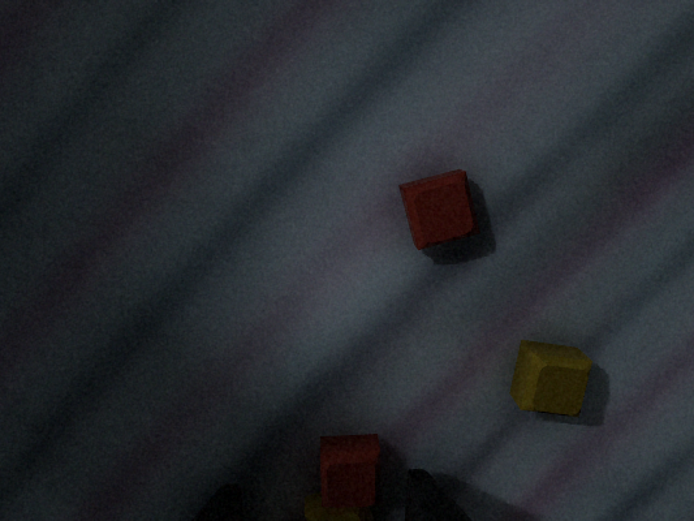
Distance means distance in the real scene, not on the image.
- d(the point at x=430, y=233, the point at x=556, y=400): 34 millimetres
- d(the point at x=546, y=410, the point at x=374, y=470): 29 millimetres
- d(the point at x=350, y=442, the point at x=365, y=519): 13 millimetres
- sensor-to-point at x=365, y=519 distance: 108 millimetres
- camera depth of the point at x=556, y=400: 103 millimetres
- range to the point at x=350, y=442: 109 millimetres
